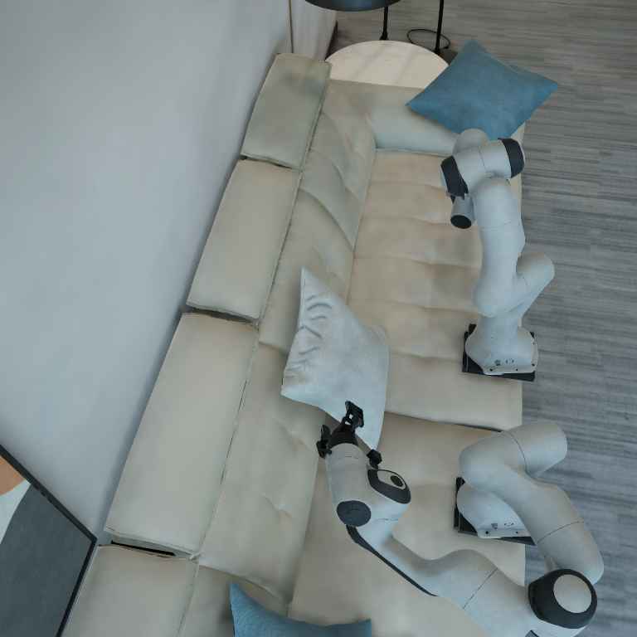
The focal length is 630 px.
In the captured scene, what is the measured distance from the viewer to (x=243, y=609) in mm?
1326

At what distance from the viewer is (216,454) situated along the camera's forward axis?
1.464 metres

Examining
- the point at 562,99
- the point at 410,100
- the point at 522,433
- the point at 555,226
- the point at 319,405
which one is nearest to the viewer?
the point at 522,433

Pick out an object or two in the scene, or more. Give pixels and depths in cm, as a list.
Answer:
- white cushion (353, 362): 175.3 cm
- blue cushion (478, 93): 241.0 cm

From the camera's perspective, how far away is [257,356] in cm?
172.3

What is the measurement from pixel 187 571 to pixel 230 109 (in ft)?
4.306

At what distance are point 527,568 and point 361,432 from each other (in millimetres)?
769

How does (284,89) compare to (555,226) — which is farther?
(555,226)

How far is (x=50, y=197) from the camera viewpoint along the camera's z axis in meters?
1.023

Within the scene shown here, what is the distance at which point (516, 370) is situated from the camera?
1.940 meters

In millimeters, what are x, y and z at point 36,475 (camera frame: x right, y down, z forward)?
(-490, 273, 1101)

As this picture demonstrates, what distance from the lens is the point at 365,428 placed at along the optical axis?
5.883 ft

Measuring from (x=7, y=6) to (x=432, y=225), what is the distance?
68.32 inches

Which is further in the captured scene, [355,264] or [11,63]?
[355,264]

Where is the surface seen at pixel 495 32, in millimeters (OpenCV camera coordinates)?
(1064, -1717, 3803)

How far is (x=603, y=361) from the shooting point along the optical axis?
8.123 feet

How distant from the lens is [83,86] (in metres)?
1.076

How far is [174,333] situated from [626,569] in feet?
5.274
